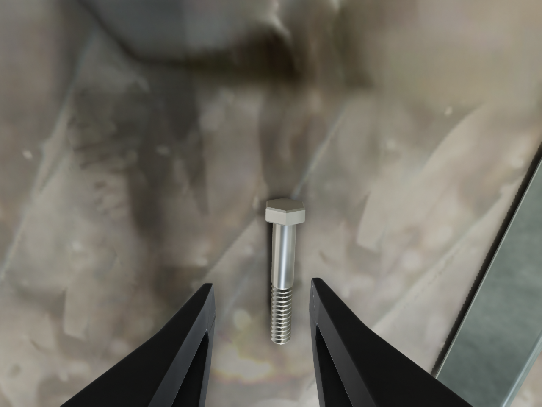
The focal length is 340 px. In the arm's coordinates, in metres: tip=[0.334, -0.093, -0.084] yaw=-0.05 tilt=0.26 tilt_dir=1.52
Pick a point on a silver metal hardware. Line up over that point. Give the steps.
Silver metal hardware: at (288, 210)
Where the gripper would land: (262, 276)
Error right in the picture ≈ 0.009 m
Error up in the picture ≈ 0.029 m
Picture right, in the arm's axes = (cos(yaw), sin(yaw)) = (cos(-0.05), sin(-0.05)) = (0.999, -0.050)
Picture up, in the arm's axes = (-sin(yaw), cos(yaw)) = (0.050, 0.999)
Move = error right * picture right + error up * picture up = 0.009 * (0.999, -0.050) + 0.029 * (0.050, 0.999) = (0.010, 0.029) m
Target = tip + move = (0.334, -0.093) + (0.010, 0.029) = (0.344, -0.064) m
Distance to move = sqrt(0.010^2 + 0.029^2) = 0.031 m
Already lined up (within 0.02 m)? 0.031 >= 0.02, so no
